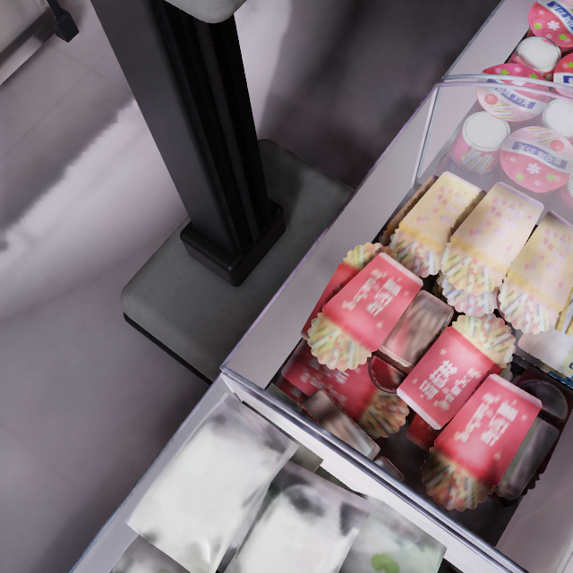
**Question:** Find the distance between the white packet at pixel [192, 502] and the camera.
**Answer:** 422 millimetres

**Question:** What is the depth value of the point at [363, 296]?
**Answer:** 514 millimetres

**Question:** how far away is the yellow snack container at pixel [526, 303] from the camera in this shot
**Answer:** 506 millimetres

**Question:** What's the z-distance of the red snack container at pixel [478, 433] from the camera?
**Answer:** 480 millimetres

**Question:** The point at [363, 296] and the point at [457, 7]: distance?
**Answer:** 1379 millimetres

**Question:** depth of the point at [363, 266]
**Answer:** 539 millimetres

